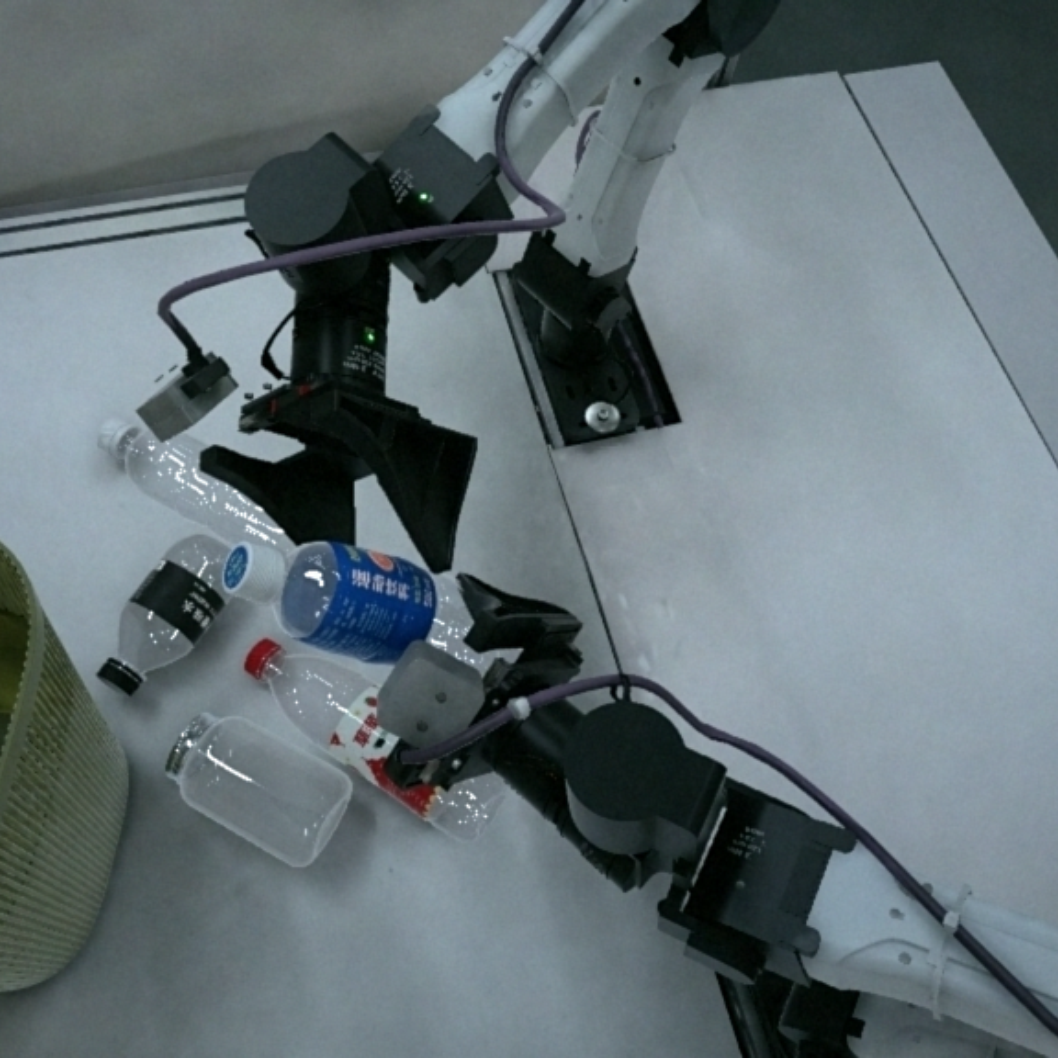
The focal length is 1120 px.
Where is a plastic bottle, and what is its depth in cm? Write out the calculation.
Pixel: (195, 588)
Edges: (123, 671), (222, 543)
Apparent span = √((222 - 123)² + (671 - 543)²) = 162 px
True span ≈ 12.2 cm
Distance = focal length × true span / apparent span = 1120 × 12.2 / 162 = 84.3 cm
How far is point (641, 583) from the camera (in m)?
0.962
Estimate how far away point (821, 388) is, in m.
1.069
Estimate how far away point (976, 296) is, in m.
1.139
